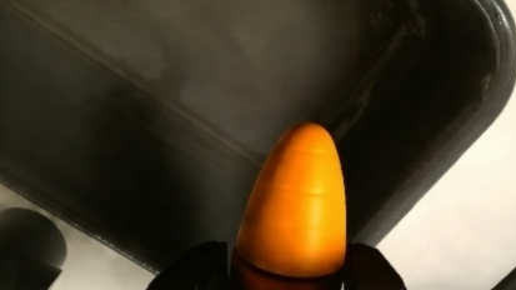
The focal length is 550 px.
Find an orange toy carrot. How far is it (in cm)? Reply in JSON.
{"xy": [272, 229], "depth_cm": 16.8}
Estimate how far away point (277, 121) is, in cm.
28.0
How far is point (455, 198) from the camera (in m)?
0.221
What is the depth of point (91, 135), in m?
0.261
